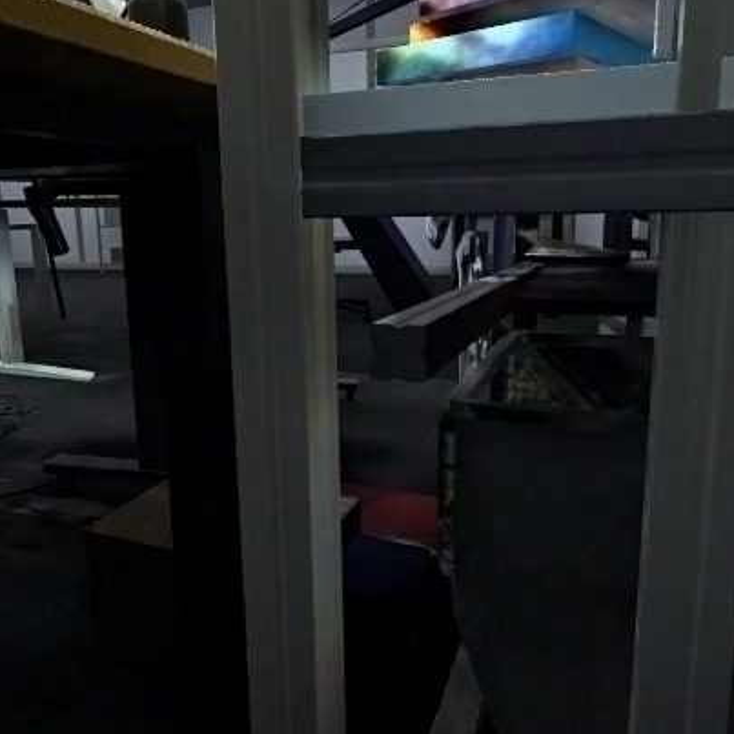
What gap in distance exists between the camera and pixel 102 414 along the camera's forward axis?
7.347 ft

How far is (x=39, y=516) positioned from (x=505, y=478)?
114.7 centimetres

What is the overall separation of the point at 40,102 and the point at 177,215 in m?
0.181

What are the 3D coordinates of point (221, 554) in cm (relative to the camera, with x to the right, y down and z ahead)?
(-14.6, 18.7, 68.8)

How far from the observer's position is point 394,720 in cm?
90.0

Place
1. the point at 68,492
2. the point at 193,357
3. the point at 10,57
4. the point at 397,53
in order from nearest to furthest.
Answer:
the point at 10,57
the point at 397,53
the point at 193,357
the point at 68,492

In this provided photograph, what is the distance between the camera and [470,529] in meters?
0.808

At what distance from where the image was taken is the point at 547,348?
1.161 meters

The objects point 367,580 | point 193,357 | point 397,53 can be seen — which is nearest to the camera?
point 397,53

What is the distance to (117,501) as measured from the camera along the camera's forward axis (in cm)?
156.5

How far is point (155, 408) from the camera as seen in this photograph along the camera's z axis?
1.493 meters

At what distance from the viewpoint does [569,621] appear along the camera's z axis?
79.6cm

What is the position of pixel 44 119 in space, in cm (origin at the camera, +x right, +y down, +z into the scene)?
(-21.9, -16.8, 45.4)

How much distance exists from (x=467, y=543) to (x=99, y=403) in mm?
1876

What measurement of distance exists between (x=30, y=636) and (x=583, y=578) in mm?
844

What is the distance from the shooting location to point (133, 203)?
1389mm

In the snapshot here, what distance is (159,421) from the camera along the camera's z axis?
1499mm

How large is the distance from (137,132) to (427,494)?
3.924ft

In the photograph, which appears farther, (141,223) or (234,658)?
(141,223)

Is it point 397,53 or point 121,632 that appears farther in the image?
point 121,632

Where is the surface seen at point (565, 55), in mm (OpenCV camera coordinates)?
(144, -226, 494)

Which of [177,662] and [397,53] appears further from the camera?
[177,662]

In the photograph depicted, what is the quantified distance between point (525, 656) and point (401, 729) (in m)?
0.193
